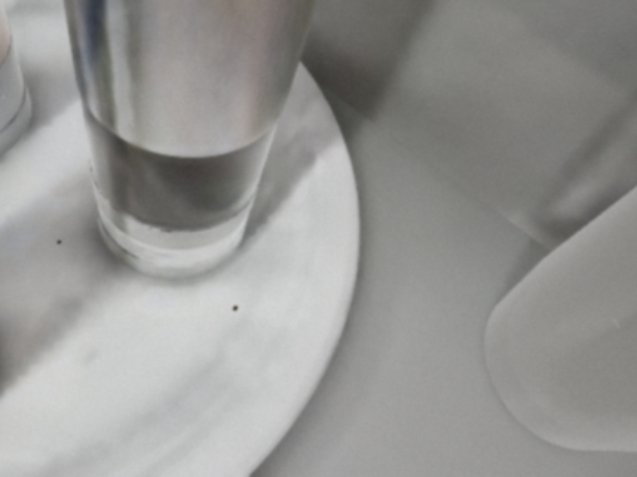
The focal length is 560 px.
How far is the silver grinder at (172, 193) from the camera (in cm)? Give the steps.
Physical span ≈ 4.4 cm
Edges: (92, 184), (252, 203)
Span in the image = √((252 − 92)² + (203 − 184)²) = 161 px
Distance from the camera = focal length × physical span ÷ span in the image = 560 × 4.4 ÷ 161 = 15.3 cm
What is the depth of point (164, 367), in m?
0.169
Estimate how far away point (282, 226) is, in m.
0.195
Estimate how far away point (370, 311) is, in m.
0.195
